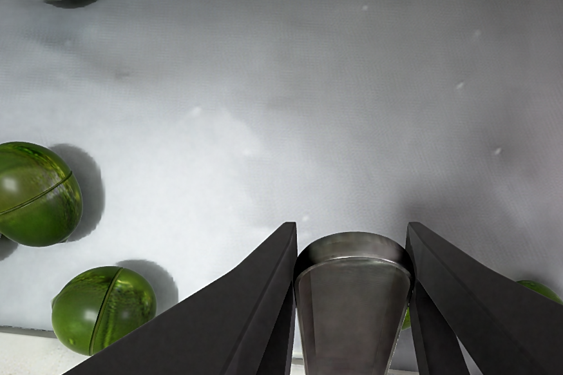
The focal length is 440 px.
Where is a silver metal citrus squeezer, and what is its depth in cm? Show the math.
Position in the image: (332, 288)
Opposite edges: (297, 316), (405, 316)
Apparent size = 405 - 297 = 108 px
True size: about 2.7 cm
Depth = focal length * true size / apparent size = 440 * 2.7 / 108 = 11.0 cm
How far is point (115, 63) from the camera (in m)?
0.298
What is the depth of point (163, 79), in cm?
29.7
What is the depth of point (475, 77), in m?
0.298
